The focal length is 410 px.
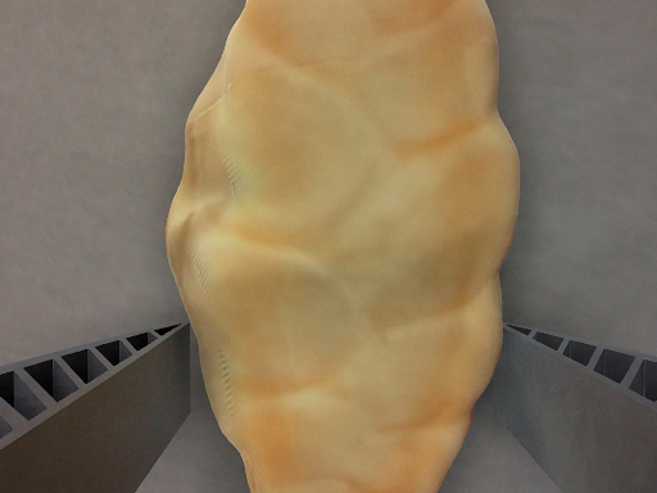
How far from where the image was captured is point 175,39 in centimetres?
11.9

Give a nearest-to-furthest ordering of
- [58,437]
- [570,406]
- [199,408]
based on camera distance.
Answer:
[58,437] → [570,406] → [199,408]

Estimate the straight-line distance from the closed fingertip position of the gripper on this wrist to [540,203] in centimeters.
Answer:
7.5

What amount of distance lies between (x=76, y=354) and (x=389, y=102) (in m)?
0.084

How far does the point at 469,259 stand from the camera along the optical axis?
0.292 ft

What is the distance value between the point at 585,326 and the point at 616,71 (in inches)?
2.96

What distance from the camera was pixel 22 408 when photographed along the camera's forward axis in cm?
6.9

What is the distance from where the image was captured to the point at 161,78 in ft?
0.391

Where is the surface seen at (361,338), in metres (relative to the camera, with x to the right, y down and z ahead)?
(0.007, 0.020, 0.088)

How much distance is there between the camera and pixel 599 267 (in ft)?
0.403

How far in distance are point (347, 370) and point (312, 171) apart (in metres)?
0.043

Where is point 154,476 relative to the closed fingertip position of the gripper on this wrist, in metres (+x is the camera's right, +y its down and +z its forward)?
(-0.056, 0.036, 0.009)

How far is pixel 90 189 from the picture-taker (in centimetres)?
12.1

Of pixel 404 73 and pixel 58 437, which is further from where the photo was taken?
pixel 404 73

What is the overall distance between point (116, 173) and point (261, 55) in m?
0.061

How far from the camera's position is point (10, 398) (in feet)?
0.241

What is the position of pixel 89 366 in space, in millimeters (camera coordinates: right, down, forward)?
(-51, 26, 88)

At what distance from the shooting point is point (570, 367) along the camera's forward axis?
7.7 cm

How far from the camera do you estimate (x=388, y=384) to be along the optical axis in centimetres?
9.0

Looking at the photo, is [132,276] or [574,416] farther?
[132,276]

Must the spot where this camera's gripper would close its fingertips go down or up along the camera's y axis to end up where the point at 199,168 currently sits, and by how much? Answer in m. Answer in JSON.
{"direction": "up", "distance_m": 0.052}

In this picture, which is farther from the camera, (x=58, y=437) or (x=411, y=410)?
(x=411, y=410)

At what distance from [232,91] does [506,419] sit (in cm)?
10.3

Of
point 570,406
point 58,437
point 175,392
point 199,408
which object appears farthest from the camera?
point 199,408

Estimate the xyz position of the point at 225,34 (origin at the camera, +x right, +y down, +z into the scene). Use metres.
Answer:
(-0.030, -0.061, 0.119)

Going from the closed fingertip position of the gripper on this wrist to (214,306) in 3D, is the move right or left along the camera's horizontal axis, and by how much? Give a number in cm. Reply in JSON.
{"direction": "left", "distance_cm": 2.9}

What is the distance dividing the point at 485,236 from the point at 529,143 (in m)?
0.050
